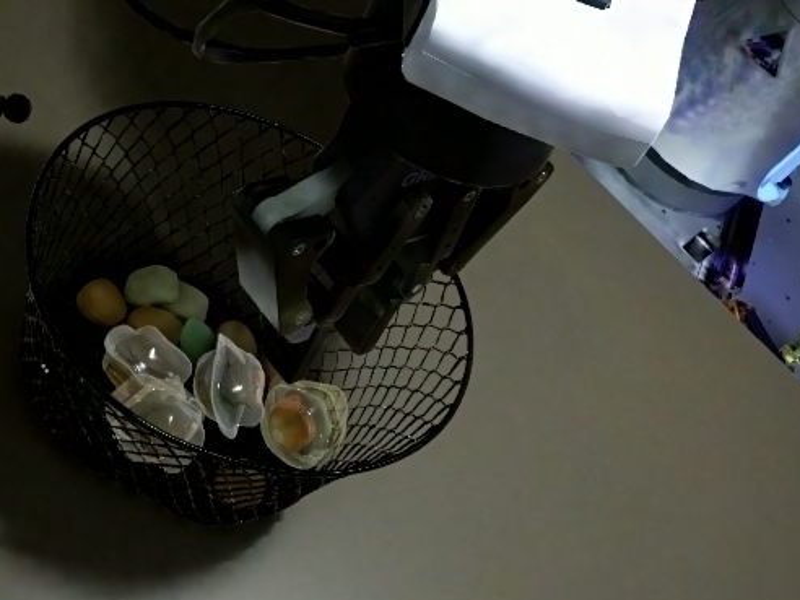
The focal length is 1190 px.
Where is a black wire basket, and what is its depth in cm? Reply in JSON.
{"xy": [150, 485], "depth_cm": 54.6}
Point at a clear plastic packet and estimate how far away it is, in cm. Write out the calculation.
Position in the image: (137, 345)
Edges: (104, 357), (183, 353)
Size in pixels = √((183 - 104)² + (357 - 353)²) = 79 px
Real size ≈ 3.7 cm
Distance from the camera = focal length · real size / size in pixels = 1190 · 3.7 / 79 = 55.7 cm
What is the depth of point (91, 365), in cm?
56.2
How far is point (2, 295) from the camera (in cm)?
56.5
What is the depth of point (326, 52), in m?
0.51
